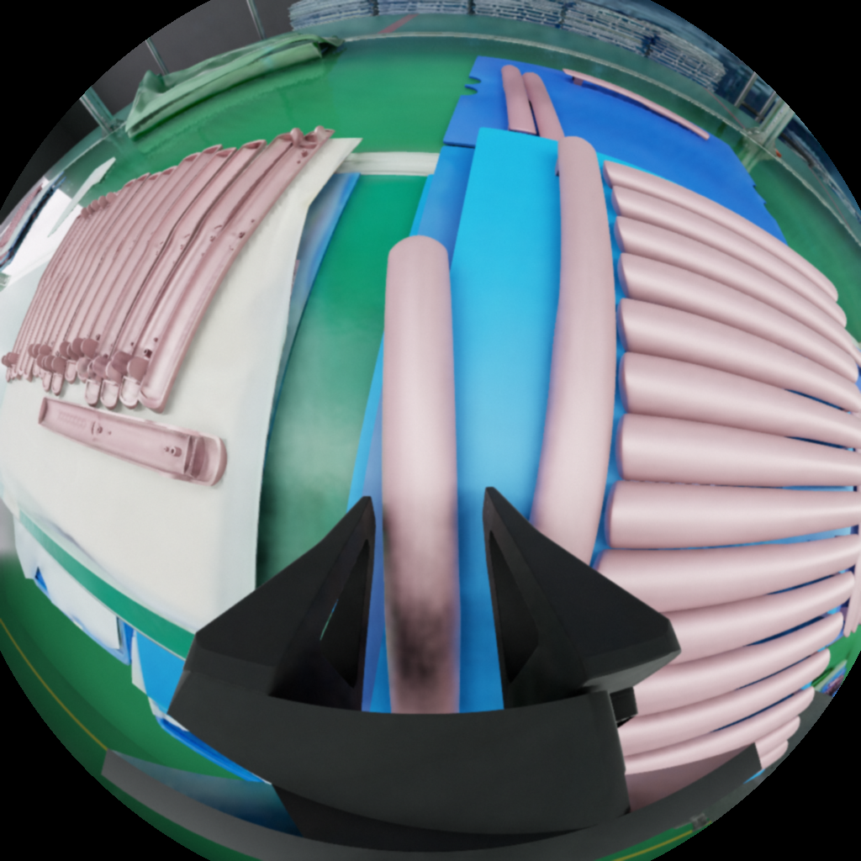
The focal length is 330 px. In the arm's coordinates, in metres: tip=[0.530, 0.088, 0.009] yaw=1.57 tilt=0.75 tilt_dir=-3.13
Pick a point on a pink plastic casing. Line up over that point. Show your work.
Pink plastic casing: pixel (79, 313)
Spot straight below the gripper: (429, 503)
Offset right in the image ≈ -0.336 m
Offset up in the image ≈ 0.155 m
Image right, in the arm's axes = (cos(yaw), sin(yaw)) = (cos(1.57), sin(1.57)) = (0.001, 1.000)
Image up, in the arm's axes = (-sin(yaw), cos(yaw)) = (-1.000, 0.001)
Move = offset right × image right + offset up × image up = -0.336 × (0.001, 1.000) + 0.155 × (-1.000, 0.001) = (-0.155, -0.336) m
Goal = tip + move = (0.530, 0.088) + (-0.155, -0.336) = (0.375, -0.248) m
Length of the move = √((-0.155)² + (-0.336)²) = 0.370 m
Lined up already (within 0.02 m)? 0.370 ≥ 0.02, so no
